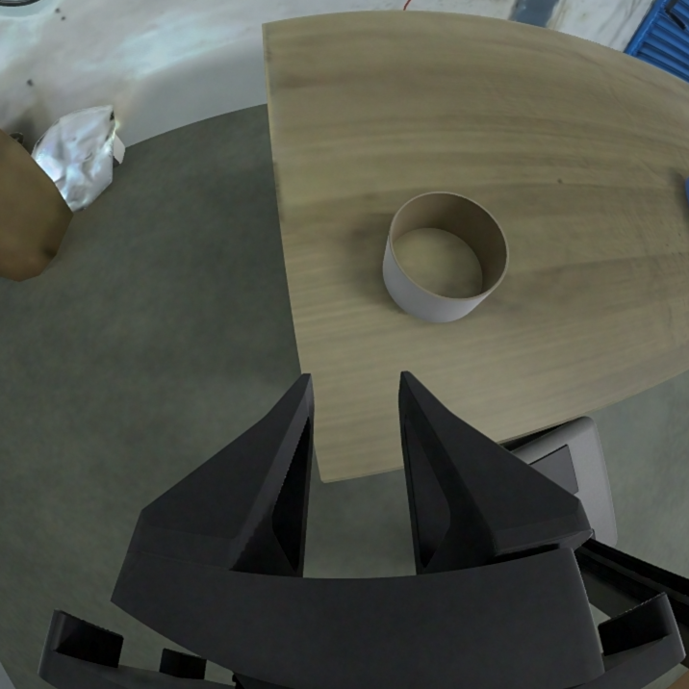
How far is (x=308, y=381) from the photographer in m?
0.11

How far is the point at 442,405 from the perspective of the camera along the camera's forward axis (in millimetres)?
85

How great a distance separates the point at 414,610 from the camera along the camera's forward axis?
3.5 centimetres

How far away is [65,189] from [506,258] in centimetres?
168.2

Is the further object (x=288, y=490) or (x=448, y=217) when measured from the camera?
(x=448, y=217)

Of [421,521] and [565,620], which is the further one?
[421,521]

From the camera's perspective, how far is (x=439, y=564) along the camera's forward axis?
0.07 meters

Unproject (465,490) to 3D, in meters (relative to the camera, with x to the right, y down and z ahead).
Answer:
(0.020, 0.025, 0.052)

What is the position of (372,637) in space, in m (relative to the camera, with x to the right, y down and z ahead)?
(0.004, 0.038, 0.033)

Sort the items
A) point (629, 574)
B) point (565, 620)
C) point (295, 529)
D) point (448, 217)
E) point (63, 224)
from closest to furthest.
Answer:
1. point (565, 620)
2. point (295, 529)
3. point (448, 217)
4. point (629, 574)
5. point (63, 224)

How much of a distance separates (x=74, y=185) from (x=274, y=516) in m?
1.66

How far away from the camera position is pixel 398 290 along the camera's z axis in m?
0.22

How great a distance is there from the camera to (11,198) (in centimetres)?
72.7

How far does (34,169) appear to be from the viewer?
0.67 meters

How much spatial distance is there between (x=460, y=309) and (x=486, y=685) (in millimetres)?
206

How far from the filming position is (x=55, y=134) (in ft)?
2.65

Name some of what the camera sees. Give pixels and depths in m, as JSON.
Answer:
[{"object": "white cardboard tape core", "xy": [429, 306], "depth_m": 0.213}]

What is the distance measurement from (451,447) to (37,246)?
5.353ft
